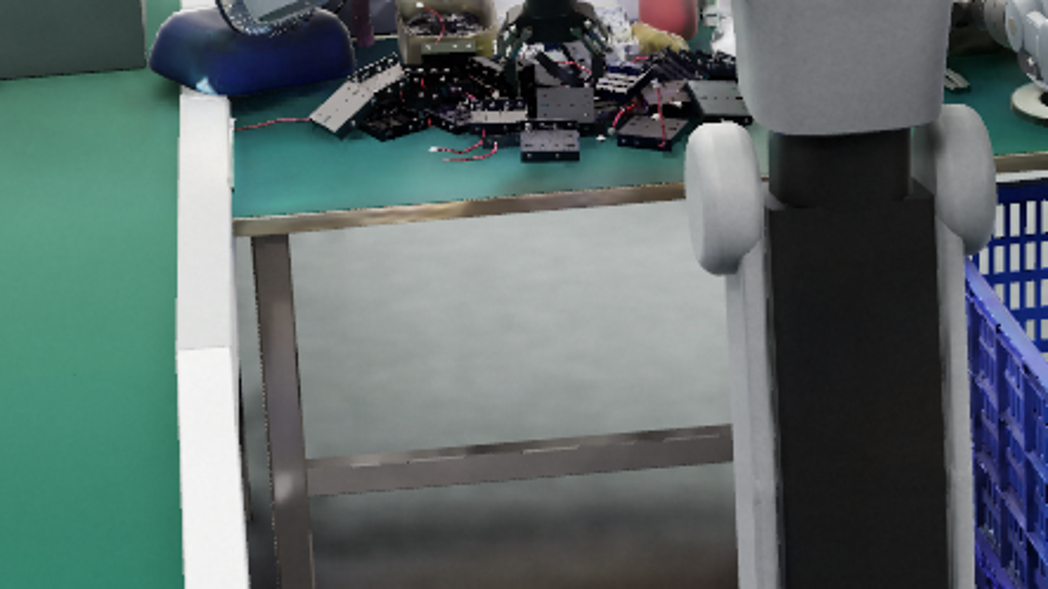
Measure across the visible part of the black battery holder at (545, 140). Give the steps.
Physical span ≈ 6.3 cm
Opposite edges: (521, 140), (579, 140)
Span in pixels = 579 - 521 = 58 px
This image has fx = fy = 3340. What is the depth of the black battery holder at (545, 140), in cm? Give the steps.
Depth = focal length * physical span / span in pixels = 3340 * 6.3 / 58 = 362.8 cm
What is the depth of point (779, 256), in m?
3.071
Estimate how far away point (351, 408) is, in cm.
473.2
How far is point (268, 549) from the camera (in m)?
4.359
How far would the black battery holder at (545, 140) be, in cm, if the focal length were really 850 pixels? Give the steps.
Depth = focal length * physical span / span in pixels = 850 * 6.3 / 58 = 92.3 cm
